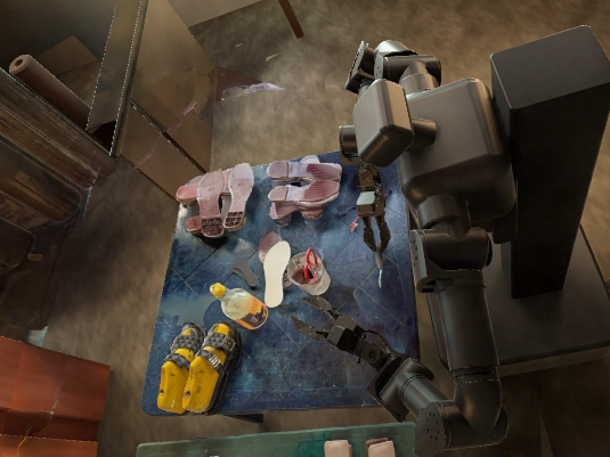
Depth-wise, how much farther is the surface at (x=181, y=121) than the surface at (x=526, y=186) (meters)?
Looks like 1.79 meters.
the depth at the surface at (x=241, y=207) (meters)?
Maybe 1.67 meters.
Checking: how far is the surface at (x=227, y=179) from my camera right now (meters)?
1.77 meters.
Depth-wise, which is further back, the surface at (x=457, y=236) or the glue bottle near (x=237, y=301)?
The glue bottle near (x=237, y=301), I'd say.
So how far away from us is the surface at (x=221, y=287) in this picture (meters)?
1.32 meters, roughly.
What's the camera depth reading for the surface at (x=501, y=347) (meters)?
Depth: 1.53 meters.
